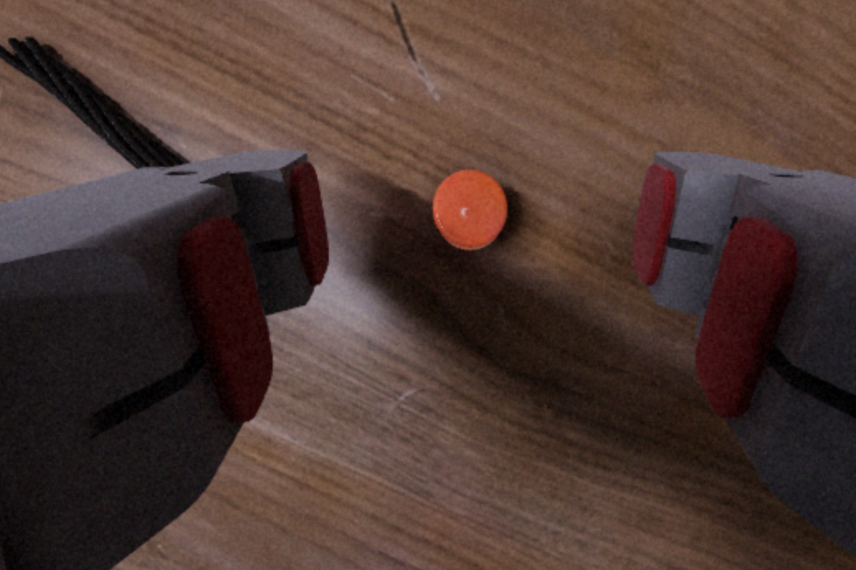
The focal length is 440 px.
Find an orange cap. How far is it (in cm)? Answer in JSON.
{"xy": [478, 218], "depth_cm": 15.4}
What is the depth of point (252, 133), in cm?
17.1
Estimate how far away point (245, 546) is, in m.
0.20
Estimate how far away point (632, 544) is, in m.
0.20
